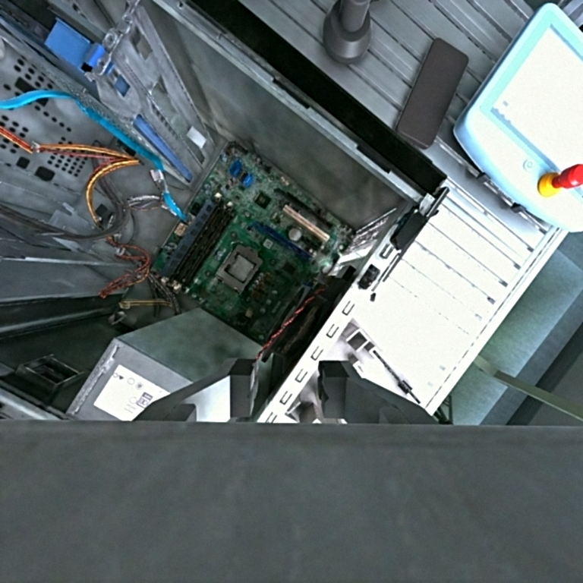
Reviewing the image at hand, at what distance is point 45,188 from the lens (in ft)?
0.767

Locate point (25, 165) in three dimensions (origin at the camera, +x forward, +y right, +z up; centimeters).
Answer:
(20.8, -32.2, 15.2)

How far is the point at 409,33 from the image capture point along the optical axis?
0.922ft

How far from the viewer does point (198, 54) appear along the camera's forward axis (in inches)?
6.51

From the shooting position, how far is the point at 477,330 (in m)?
0.336

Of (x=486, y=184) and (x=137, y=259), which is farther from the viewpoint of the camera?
(x=486, y=184)

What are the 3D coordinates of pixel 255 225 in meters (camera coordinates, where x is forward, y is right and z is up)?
(0.279, -0.058, 0.106)

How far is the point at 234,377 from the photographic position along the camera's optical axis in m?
0.068

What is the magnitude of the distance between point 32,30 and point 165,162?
0.329 feet

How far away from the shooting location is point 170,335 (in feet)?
0.617

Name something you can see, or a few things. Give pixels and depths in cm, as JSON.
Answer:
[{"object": "dark rounded rectangular slab", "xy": [418, 127], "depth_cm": 28.6}, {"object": "dark grey knob", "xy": [345, 20], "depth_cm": 24.6}, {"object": "ram stick", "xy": [204, 215], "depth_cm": 25.4}]

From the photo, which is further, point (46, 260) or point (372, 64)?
point (372, 64)

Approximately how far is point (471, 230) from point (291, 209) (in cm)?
35.0

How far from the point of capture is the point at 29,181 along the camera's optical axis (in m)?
0.218

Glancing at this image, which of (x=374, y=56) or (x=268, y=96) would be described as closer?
(x=268, y=96)

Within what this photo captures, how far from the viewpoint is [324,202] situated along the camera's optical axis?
0.870 ft

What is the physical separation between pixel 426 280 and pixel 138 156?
1.764 feet

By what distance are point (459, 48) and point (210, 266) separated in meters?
0.550
